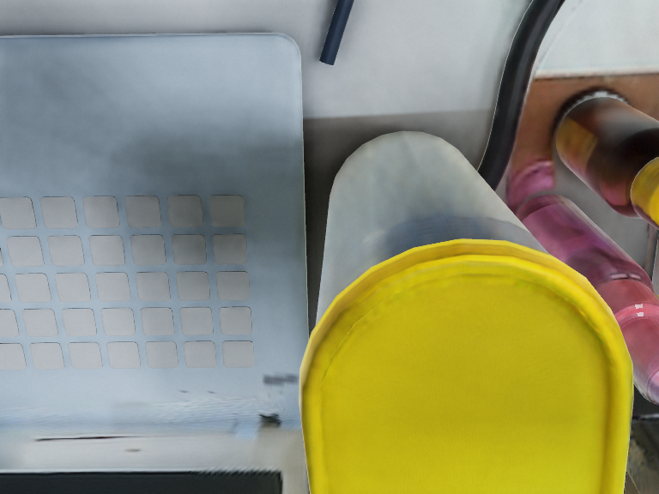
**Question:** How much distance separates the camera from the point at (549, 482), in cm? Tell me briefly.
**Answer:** Approximately 18.9 centimetres.

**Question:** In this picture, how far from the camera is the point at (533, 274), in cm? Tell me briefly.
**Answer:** About 16.1 centimetres from the camera.

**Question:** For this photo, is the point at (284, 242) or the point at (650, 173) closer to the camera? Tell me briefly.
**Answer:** The point at (650, 173), I think.

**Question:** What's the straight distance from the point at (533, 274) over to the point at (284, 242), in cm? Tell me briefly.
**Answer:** ~16.7 centimetres

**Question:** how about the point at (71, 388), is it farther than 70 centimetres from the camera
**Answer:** No

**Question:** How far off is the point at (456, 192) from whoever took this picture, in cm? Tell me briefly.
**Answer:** Roughly 21.5 centimetres from the viewpoint.

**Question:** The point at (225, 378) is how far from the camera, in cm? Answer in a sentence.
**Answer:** The depth is 34.3 centimetres.

